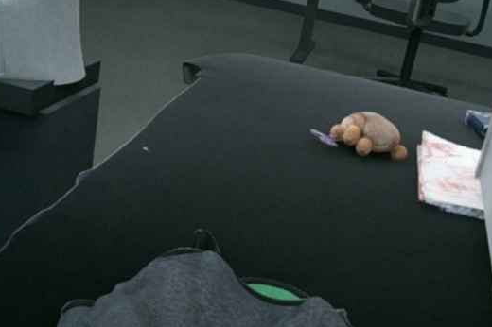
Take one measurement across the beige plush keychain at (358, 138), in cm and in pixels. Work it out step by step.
Actual size: about 4.8 cm
Endpoints: (357, 153), (362, 112)
Apparent size = sqrt((362 - 357)^2 + (153 - 112)^2) = 41 px
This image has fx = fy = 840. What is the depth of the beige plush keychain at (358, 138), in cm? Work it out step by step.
Depth = focal length * actual size / apparent size = 840 * 4.8 / 41 = 98.3 cm
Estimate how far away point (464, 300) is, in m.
0.652
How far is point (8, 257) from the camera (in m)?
0.573
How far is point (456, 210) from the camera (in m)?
0.824
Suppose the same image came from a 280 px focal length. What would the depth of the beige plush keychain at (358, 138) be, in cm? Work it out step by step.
Depth = focal length * actual size / apparent size = 280 * 4.8 / 41 = 32.8 cm
